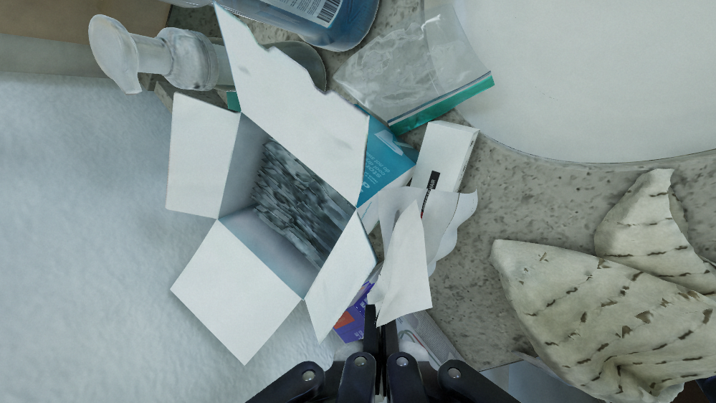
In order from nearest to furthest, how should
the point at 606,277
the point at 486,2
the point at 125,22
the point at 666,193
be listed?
the point at 666,193 < the point at 606,277 < the point at 125,22 < the point at 486,2

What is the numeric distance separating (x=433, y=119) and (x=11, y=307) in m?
0.359

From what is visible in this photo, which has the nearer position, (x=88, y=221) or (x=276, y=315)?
(x=276, y=315)

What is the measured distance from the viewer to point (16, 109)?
27.5 cm

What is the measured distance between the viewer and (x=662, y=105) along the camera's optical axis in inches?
9.81

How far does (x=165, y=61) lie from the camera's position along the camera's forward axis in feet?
0.669

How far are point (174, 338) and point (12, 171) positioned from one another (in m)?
0.190

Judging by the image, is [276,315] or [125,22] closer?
[276,315]

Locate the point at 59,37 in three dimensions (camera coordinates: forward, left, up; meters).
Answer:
(0.272, 0.270, 0.150)

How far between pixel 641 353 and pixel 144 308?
1.317 ft

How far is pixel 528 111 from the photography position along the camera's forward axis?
30.2cm

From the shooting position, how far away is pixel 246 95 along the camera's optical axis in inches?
6.51

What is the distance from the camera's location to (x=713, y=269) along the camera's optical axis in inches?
7.08

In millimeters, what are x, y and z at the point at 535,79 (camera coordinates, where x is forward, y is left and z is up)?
(310, -216, 146)

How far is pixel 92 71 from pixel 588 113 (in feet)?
1.832

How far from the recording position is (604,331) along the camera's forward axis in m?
0.199

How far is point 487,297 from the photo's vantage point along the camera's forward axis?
30.2 cm
